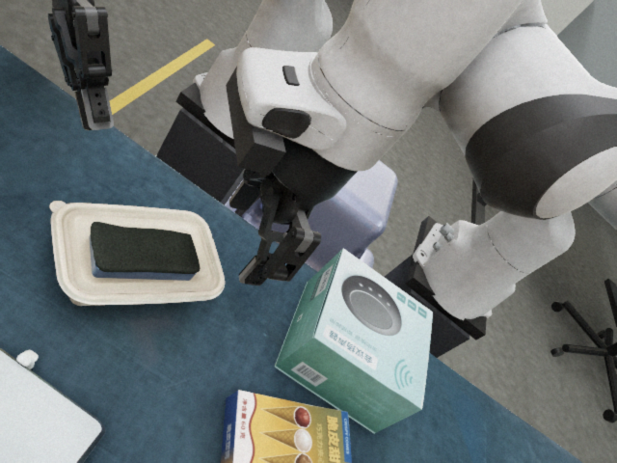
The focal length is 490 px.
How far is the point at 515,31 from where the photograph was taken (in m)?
0.337

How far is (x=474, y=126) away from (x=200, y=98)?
1.915 ft

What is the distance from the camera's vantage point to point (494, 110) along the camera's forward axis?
1.064ft

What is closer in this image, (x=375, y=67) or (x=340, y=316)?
(x=375, y=67)

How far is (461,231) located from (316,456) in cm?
50.1

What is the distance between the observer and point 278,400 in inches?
22.09

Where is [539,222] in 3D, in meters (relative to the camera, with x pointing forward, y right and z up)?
(0.742, 0.347, 0.014)

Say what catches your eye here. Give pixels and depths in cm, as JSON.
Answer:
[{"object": "speaker box", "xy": [371, 343], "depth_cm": 60.2}, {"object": "black eraser", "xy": [152, 249], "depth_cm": 52.8}]

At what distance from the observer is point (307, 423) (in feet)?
1.851

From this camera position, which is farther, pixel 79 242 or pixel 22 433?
pixel 79 242

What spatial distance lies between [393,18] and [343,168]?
0.387ft

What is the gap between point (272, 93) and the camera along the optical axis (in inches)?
13.02

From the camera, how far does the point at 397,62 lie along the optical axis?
1.014ft

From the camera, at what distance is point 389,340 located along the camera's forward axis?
623mm

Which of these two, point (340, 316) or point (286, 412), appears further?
point (340, 316)

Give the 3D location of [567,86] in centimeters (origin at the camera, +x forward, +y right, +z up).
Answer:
(30.7, 16.1, 9.0)

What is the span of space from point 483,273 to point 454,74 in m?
0.558

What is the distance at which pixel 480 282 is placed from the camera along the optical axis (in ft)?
2.713
